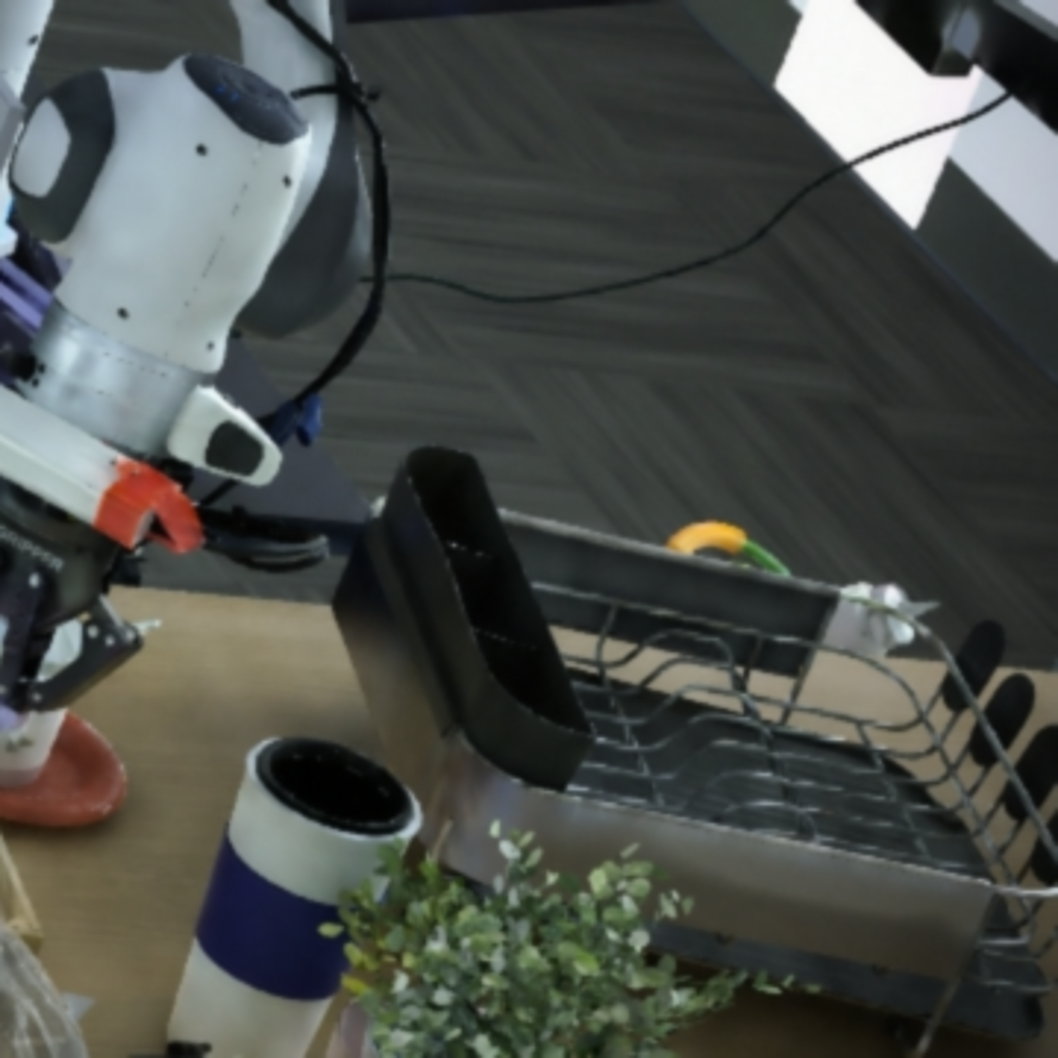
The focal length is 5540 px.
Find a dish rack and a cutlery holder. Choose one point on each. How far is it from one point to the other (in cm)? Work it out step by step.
Dish rack: pixel (850, 894), depth ≈ 290.1 cm
Cutlery holder: pixel (474, 677), depth ≈ 287.0 cm
Difference across the image ≈ 22.9 cm
Depth difference = 290.1 - 287.0 = 3.1 cm
Straight-line distance = sqrt(difference across the image^2 + depth difference^2) = sqrt(22.9^2 + 3.1^2) = 23.1 cm
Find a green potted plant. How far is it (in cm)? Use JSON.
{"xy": [574, 971], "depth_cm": 255.8}
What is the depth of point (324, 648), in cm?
318.4
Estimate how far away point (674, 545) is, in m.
3.60
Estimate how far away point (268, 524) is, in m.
2.66
